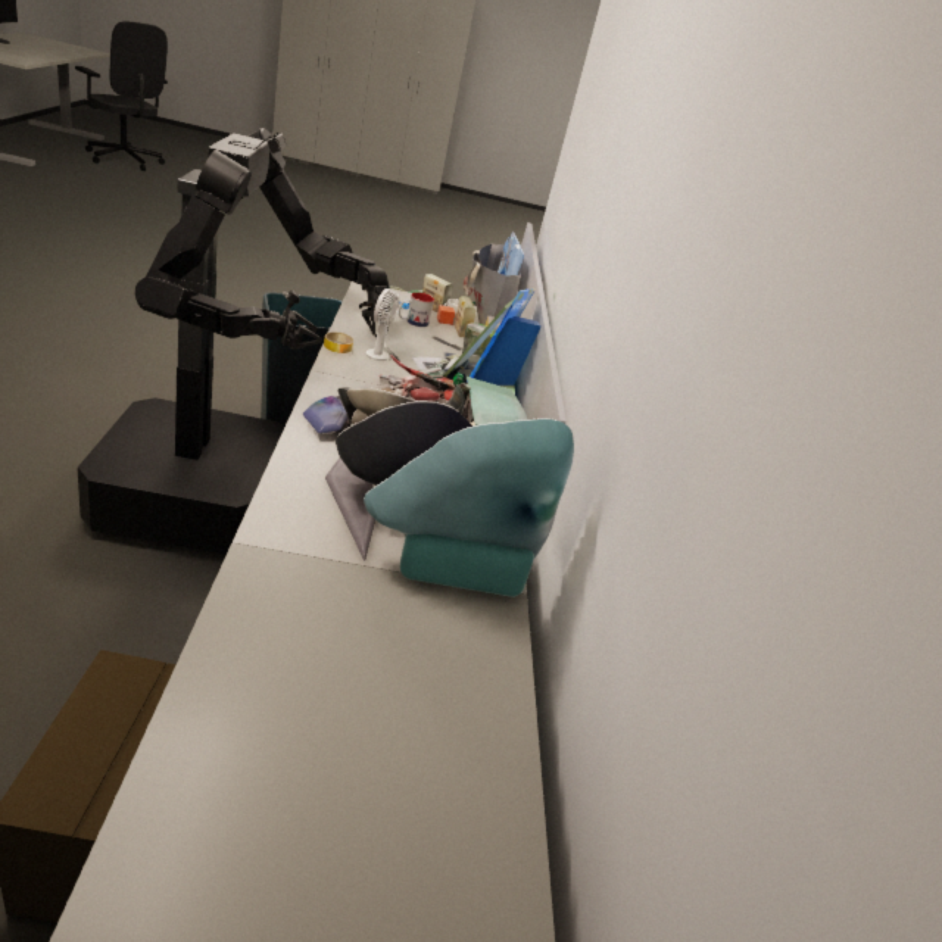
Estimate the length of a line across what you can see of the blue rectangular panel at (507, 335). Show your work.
True size: about 11.5 cm
Endpoints: (496, 329), (529, 348)
Size in pixels = sqrt((529 - 496)^2 + (348 - 329)^2) = 38 px
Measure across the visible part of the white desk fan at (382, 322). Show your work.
True size: about 21.9 cm
Endpoints: (375, 360), (390, 290)
Size in pixels = sqrt((390 - 375)^2 + (360 - 290)^2) = 72 px
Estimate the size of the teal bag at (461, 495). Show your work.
True size: about 33.3 cm
Endpoints: (382, 482), (556, 512)
Size in pixels = sqrt((556 - 382)^2 + (512 - 482)^2) = 177 px
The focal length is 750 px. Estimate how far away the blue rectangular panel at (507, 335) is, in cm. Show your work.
Distance from the camera = focal length * true size / size in pixels = 750 * 11.5 / 38 = 227.0 cm
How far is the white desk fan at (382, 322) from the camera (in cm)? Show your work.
Distance from the camera = focal length * true size / size in pixels = 750 * 21.9 / 72 = 228.1 cm
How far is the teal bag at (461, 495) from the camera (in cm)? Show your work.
Distance from the camera = focal length * true size / size in pixels = 750 * 33.3 / 177 = 141.1 cm
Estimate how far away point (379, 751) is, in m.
1.14
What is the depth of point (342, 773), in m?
1.10
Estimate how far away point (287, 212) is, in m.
2.46
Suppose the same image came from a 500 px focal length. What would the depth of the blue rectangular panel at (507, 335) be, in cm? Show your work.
Distance from the camera = focal length * true size / size in pixels = 500 * 11.5 / 38 = 151.3 cm
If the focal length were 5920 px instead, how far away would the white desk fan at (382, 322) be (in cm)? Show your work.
Distance from the camera = focal length * true size / size in pixels = 5920 * 21.9 / 72 = 1800.7 cm
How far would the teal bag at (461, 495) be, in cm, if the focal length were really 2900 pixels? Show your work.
Distance from the camera = focal length * true size / size in pixels = 2900 * 33.3 / 177 = 545.6 cm
